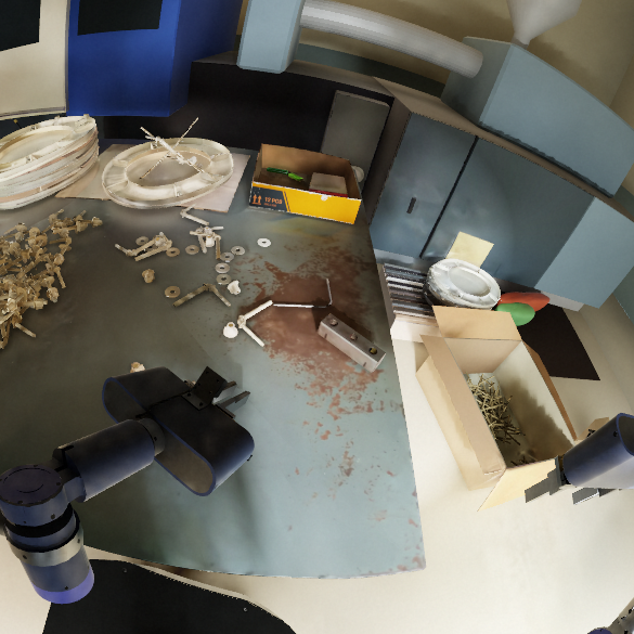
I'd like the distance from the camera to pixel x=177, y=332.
541 millimeters.

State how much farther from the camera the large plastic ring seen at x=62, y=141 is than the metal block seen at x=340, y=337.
132 millimeters.

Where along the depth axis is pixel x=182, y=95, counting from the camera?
1550 millimeters.

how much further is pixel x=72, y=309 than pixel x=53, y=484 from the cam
341 millimeters.

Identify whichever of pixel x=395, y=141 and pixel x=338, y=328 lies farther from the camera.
Pixel x=395, y=141.

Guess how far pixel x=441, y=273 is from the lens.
1821 millimeters.

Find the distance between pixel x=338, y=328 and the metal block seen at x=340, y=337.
16 millimeters.

